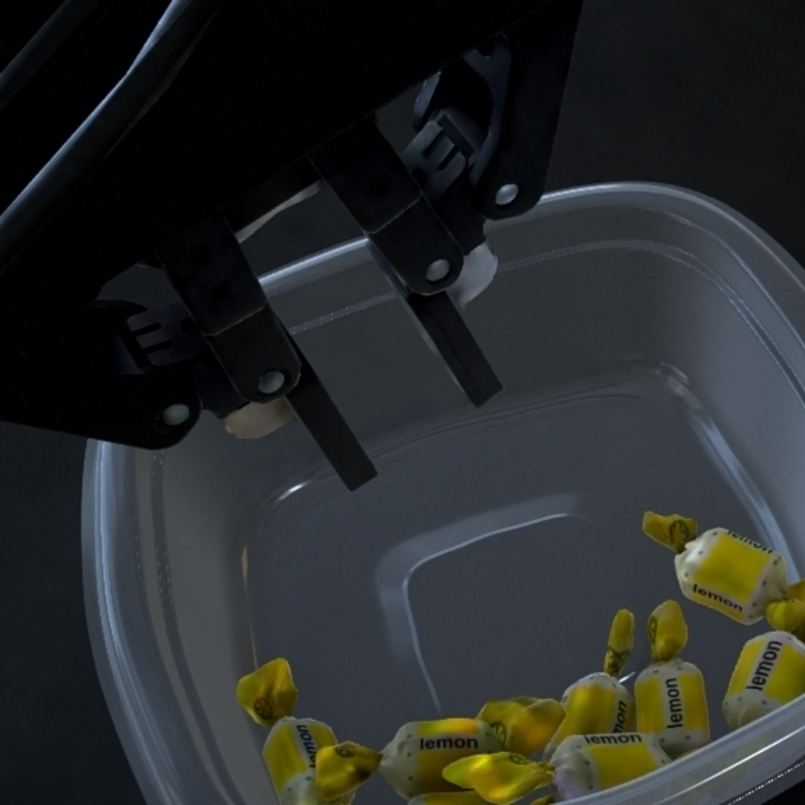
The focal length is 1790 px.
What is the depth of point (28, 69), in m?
0.152
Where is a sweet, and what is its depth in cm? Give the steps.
Position in the image: (716, 558)
Edges: (706, 604), (738, 535)
Apparent span = sqrt((738 - 706)^2 + (604 - 535)^2) = 76 px
Actual span ≈ 1.8 cm
Distance from the camera = focal length * actual span / apparent span = 1790 * 1.8 / 76 = 42.4 cm
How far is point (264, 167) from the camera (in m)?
0.167
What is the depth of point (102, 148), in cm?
14.3
